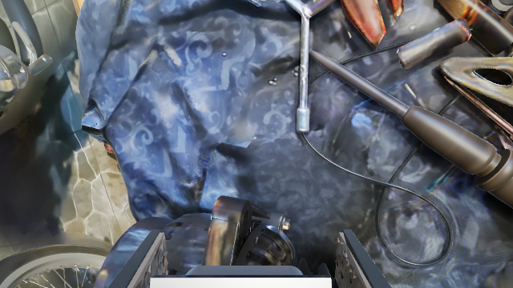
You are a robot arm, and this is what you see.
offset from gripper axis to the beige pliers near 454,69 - 5.3 inches right, then 3.4 inches up
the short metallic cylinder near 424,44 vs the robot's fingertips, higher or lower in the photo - higher
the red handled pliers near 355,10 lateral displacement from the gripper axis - 2.9 inches right
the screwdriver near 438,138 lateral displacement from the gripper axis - 5.0 inches right
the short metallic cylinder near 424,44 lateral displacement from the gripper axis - 4.4 inches right
